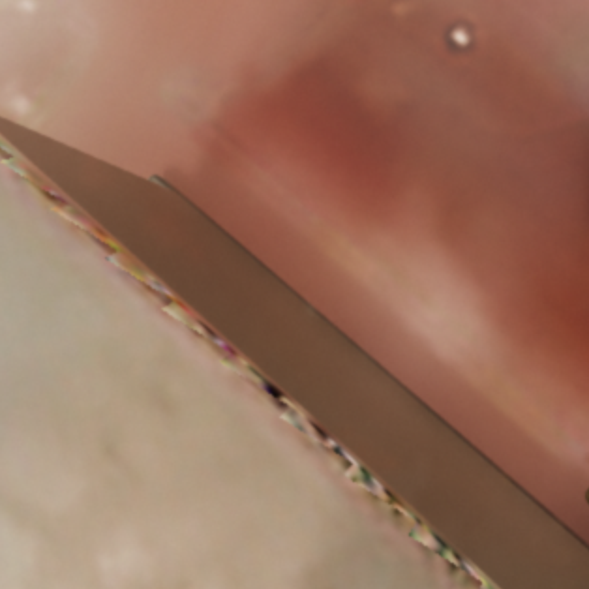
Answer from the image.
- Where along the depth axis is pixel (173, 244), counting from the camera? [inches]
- 4.9 in
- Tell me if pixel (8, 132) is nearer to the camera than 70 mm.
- No
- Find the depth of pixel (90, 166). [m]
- 0.133 m
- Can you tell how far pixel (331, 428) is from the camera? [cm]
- 9.5 cm
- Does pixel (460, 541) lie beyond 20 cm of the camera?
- No
